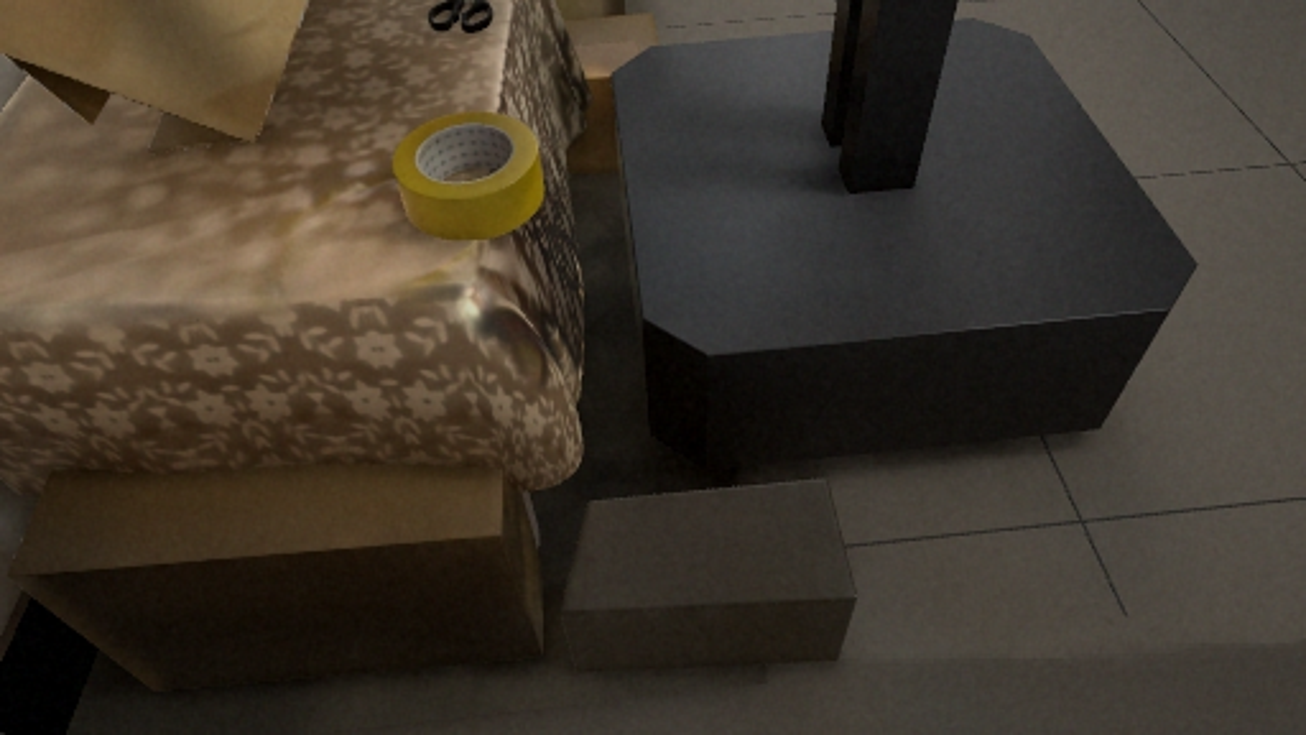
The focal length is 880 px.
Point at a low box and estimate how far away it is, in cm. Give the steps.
Position in the image: (638, 603)
Opposite edges: (564, 594), (849, 567)
Size in the image = sqrt((849 - 564)^2 + (594 - 567)^2) = 286 px
Actual size ≈ 27.2 cm
Distance = focal length * actual size / size in the image = 880 * 27.2 / 286 = 83.7 cm
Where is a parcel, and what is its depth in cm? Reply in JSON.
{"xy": [325, 552], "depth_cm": 74.2}
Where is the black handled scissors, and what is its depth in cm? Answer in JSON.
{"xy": [440, 8], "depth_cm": 94.1}
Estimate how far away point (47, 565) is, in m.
0.740
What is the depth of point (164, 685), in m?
0.923
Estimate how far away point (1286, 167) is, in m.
1.429
